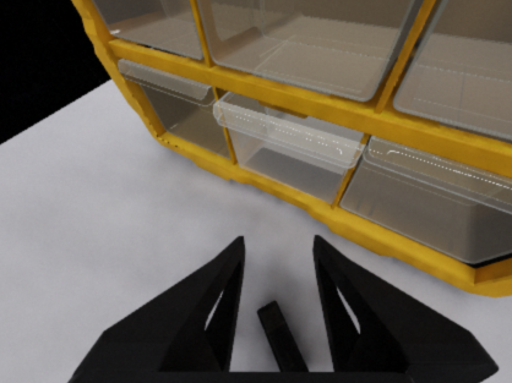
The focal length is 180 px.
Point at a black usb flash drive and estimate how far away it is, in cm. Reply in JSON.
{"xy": [272, 313], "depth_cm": 14.4}
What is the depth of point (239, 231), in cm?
19.4
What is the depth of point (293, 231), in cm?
19.3
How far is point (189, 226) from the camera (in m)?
0.197
